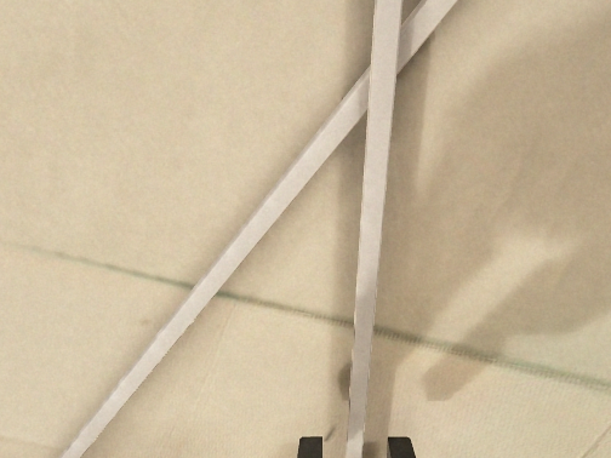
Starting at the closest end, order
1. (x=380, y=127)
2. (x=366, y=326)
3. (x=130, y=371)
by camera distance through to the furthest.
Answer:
(x=380, y=127), (x=366, y=326), (x=130, y=371)

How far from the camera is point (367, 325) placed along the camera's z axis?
148 mm

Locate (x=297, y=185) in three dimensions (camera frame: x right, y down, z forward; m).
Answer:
(-0.002, -0.011, 0.134)

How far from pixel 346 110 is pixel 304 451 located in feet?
0.342

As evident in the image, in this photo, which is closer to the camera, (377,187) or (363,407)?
(377,187)

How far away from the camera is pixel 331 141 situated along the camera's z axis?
0.418ft

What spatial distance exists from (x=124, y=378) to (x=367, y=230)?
0.308ft

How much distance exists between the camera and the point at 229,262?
14.6cm

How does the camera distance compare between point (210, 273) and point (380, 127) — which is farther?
point (210, 273)

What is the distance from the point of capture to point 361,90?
0.121 metres

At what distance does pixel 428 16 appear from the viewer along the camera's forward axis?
113 millimetres

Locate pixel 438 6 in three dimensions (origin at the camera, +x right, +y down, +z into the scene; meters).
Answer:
(0.028, -0.046, 0.112)

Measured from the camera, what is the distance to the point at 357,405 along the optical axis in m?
0.164

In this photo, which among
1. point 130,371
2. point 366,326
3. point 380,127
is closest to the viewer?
point 380,127

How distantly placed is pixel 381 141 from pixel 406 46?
21 millimetres

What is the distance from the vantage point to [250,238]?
142mm

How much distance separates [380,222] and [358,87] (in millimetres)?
33

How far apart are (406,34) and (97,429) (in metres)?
0.158

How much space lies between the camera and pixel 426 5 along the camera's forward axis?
112 mm

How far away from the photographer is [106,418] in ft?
0.591

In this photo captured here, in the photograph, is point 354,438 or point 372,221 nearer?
point 372,221

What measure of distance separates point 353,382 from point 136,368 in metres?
0.067

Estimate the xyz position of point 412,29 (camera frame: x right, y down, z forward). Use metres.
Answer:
(0.023, -0.042, 0.114)
